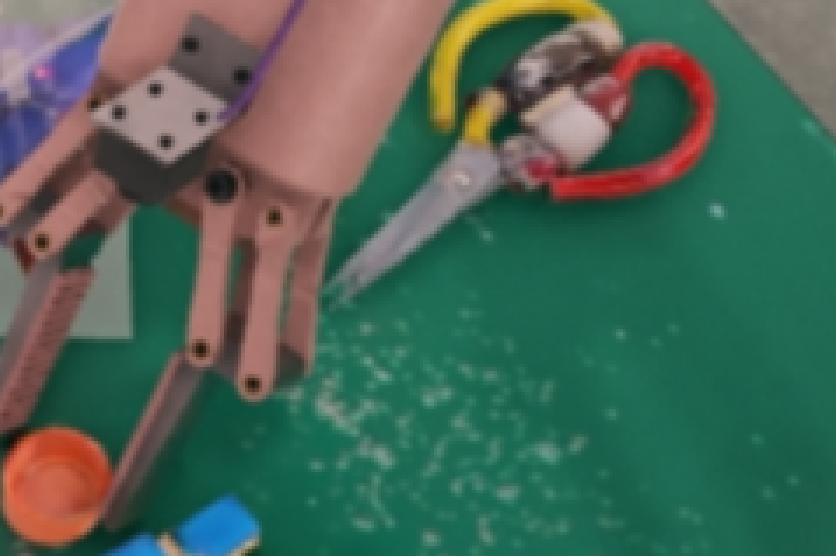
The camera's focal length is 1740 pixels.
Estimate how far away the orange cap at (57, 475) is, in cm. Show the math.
Actual size: about 3.5 cm
Endpoints: (57, 430), (57, 541)
Apparent size = 541 - 430 = 111 px
Depth = focal length * actual size / apparent size = 1740 * 3.5 / 111 = 54.9 cm
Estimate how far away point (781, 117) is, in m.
0.717
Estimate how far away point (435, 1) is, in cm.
47.5
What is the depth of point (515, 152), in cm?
66.2
